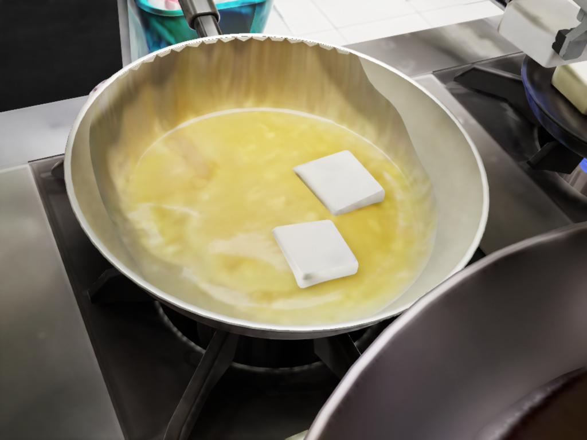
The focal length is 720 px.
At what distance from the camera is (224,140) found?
22.33 inches

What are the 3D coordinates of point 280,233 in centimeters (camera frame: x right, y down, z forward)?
(-0.9, 0.9, 50.3)

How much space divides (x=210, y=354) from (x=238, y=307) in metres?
0.035

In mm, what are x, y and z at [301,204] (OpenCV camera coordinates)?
(6, -11, 530)

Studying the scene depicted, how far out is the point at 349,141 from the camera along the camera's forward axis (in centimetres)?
58.4

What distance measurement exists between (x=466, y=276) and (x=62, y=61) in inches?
23.99

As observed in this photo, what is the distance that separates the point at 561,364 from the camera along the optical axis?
0.998 ft

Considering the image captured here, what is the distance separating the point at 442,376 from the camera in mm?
273

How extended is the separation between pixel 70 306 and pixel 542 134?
550 millimetres

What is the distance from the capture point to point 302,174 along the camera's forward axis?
548 millimetres

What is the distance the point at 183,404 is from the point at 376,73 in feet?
0.991

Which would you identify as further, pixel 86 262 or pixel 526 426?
pixel 86 262

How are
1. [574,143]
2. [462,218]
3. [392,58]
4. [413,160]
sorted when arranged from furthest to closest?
[392,58] → [574,143] → [413,160] → [462,218]

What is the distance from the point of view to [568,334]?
30.5 cm

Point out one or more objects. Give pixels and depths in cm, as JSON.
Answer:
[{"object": "white tofu block", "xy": [304, 250], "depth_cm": 49.4}]

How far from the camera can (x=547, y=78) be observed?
0.710 meters

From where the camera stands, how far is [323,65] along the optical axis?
1.941 ft
